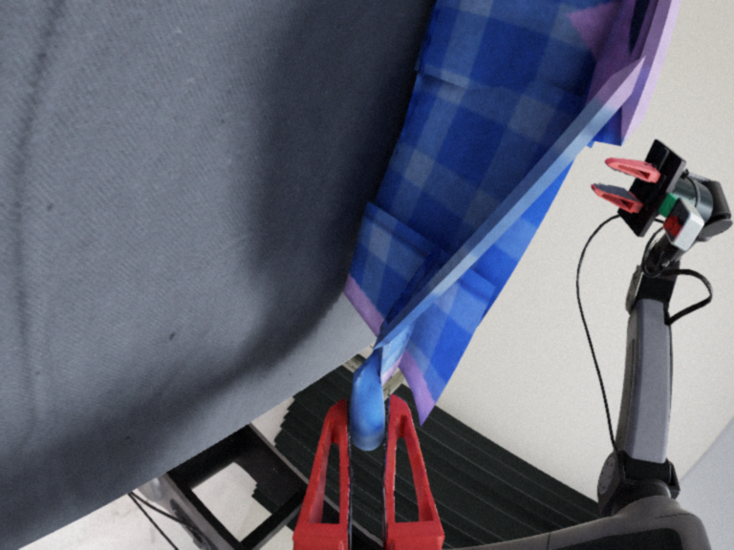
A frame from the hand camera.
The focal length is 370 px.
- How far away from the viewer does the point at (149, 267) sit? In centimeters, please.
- 8.6 cm
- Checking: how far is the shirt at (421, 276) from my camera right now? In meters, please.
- 0.123 m
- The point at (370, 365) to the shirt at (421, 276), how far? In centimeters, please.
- 3.5 cm
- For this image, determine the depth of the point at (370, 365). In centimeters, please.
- 12.2 cm
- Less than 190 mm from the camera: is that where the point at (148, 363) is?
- yes
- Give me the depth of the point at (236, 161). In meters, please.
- 0.094 m
